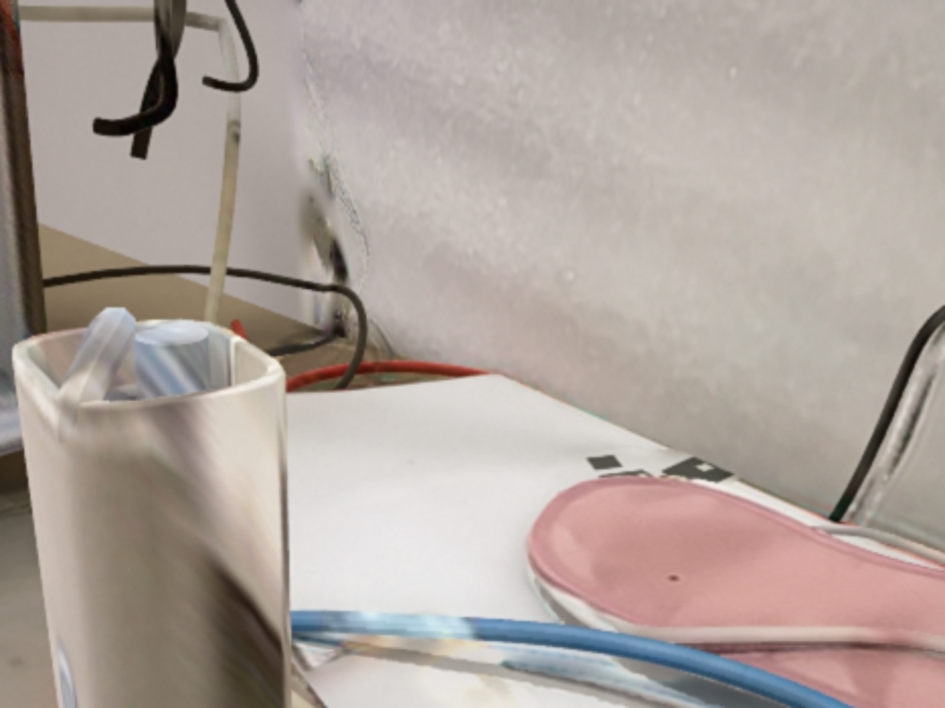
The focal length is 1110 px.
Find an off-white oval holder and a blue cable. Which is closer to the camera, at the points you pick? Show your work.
Off-white oval holder: pixel (170, 462), depth ≈ 16.8 cm
Blue cable: pixel (638, 646), depth ≈ 26.5 cm
Compare the depths: 16.8 < 26.5
Answer: off-white oval holder
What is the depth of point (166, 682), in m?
0.184
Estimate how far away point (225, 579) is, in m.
0.182
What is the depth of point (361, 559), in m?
0.328
